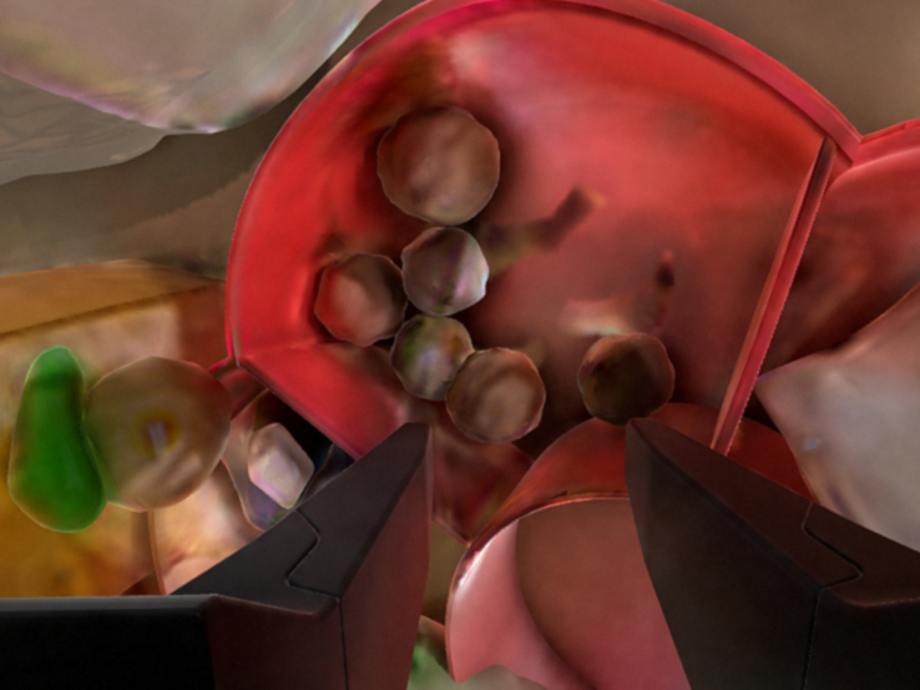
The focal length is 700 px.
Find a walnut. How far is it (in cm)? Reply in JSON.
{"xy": [440, 268], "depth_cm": 17.2}
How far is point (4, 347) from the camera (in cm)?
16.4
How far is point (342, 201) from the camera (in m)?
0.182
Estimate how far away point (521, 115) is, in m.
0.175
